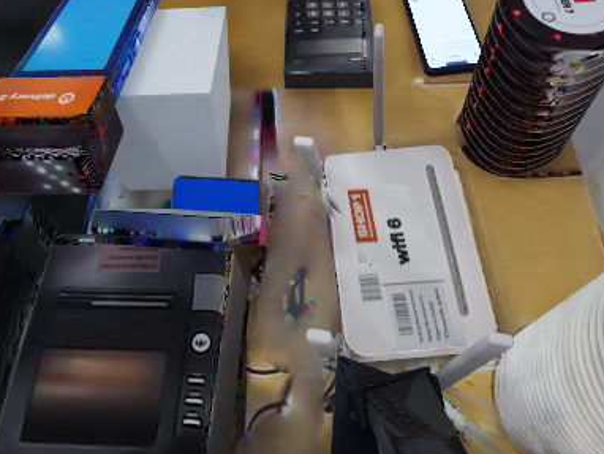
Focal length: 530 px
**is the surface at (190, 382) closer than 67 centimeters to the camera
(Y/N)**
Y.

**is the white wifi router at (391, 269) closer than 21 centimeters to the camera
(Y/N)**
N.

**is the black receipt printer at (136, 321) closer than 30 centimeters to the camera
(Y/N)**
N.

